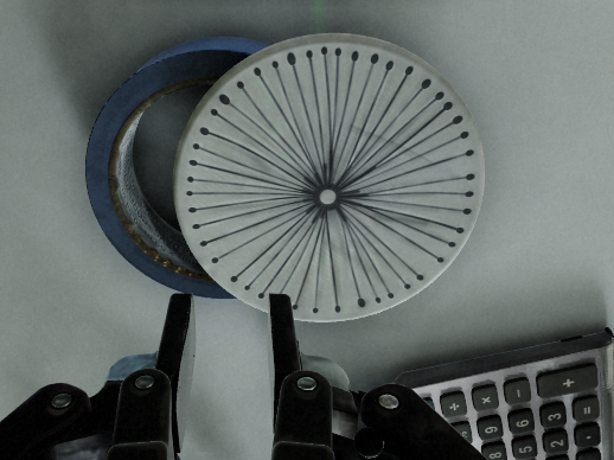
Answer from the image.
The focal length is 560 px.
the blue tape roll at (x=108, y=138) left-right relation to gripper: Left
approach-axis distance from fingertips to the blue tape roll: 1.6 inches
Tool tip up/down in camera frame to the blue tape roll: Up
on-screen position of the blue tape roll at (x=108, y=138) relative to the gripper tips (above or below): Above
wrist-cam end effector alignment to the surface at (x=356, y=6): Right by 1.7 inches; up by 3.4 inches
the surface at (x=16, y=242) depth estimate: 9.6 inches
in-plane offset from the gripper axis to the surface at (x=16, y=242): Left by 3.8 inches; down by 0.4 inches
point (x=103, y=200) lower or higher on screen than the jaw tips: Higher
